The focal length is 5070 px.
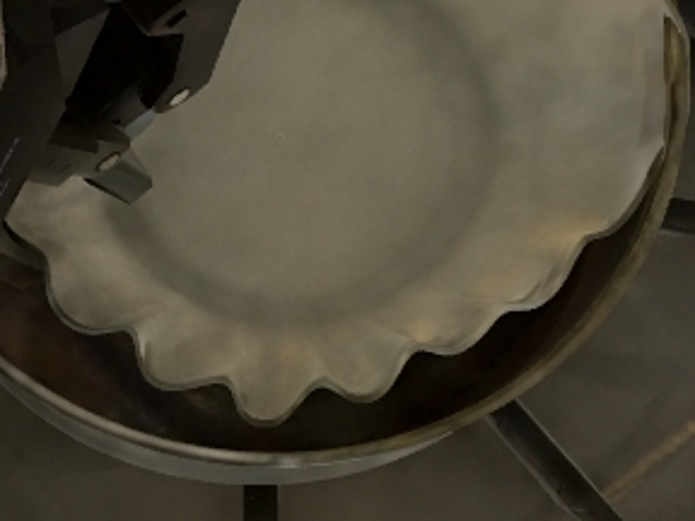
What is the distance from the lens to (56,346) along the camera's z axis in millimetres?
1026

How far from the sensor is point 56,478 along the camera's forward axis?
1.078 meters

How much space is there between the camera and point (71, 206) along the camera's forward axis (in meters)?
1.006

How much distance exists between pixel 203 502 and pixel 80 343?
67 mm

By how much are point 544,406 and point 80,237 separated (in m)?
0.137

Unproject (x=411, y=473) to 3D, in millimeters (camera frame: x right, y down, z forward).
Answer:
(14, 46, 1085)

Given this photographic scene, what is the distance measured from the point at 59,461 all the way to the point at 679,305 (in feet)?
0.456

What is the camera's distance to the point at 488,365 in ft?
3.378

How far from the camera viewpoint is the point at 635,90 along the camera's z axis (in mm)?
1007

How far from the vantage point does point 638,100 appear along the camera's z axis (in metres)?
1.005

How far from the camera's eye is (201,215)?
40.68 inches

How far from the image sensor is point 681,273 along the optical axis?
1104 mm

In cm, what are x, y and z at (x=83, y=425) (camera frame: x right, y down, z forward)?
(-5.1, 3.2, 98.3)

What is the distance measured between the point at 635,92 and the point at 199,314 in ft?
0.322

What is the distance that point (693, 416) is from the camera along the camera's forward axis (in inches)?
42.97

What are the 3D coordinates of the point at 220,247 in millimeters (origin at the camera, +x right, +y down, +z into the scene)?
(-26, -3, 1032)
